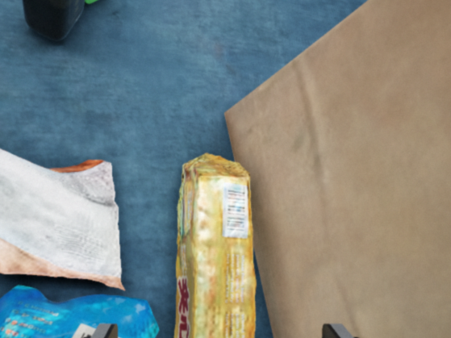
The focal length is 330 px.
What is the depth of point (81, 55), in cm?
27.8
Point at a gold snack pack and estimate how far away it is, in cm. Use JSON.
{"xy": [215, 255], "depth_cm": 22.9}
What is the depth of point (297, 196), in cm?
23.7
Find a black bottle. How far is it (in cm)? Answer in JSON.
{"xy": [46, 10], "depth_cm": 23.8}
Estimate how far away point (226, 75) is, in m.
0.33
